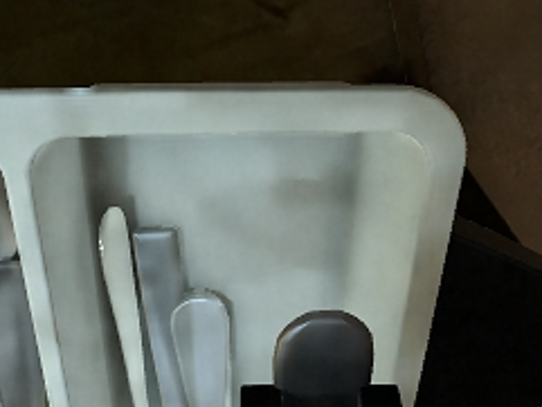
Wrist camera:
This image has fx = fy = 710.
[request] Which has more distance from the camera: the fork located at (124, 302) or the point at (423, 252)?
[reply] fork located at (124, 302)
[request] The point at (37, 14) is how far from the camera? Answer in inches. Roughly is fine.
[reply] 35
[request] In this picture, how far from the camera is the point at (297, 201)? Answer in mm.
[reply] 211
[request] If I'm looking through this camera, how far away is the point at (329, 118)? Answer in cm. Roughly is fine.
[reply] 15
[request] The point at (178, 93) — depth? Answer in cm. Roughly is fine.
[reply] 14
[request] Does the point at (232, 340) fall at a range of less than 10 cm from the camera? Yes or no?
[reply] No
